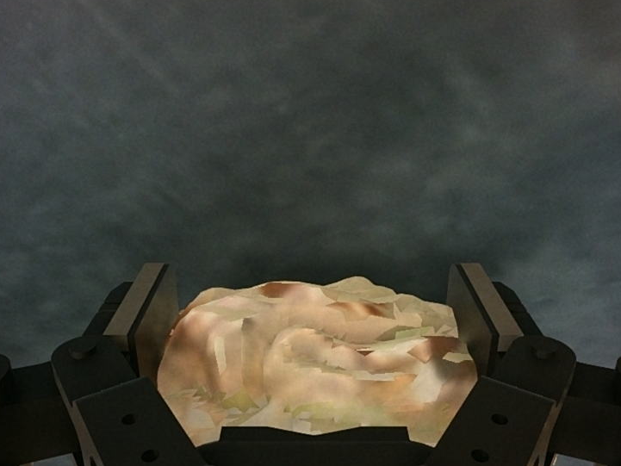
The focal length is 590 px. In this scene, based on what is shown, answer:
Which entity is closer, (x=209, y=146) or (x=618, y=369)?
(x=618, y=369)

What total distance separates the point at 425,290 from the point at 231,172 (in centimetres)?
7.7

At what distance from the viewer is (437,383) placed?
0.127 metres

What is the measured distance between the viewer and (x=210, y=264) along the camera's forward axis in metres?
0.186

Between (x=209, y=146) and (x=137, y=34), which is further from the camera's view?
(x=209, y=146)

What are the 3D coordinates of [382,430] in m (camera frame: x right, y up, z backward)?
(0.012, -0.033, -0.098)

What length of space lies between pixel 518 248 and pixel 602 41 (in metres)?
0.066

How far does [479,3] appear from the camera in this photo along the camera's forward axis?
133mm

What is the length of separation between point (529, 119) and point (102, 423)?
123 mm

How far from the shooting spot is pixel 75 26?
135 mm

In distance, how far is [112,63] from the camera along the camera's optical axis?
14.2 centimetres

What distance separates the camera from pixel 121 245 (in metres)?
0.181

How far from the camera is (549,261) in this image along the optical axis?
0.611ft

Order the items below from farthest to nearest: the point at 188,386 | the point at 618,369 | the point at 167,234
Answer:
1. the point at 167,234
2. the point at 188,386
3. the point at 618,369

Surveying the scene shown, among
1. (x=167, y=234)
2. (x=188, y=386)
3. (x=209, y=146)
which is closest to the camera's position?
(x=188, y=386)

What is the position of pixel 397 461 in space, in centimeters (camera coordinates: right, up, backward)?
(1.3, -3.5, -9.0)

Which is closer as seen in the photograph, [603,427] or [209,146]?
[603,427]

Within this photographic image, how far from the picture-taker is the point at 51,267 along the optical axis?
187mm

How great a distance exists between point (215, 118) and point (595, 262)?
0.413 ft

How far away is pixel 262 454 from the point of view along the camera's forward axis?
92 mm

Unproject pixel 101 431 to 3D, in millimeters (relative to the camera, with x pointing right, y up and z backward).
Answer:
(-31, -29, -88)

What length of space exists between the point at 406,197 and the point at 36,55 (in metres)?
0.102

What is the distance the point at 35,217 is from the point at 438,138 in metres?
0.118
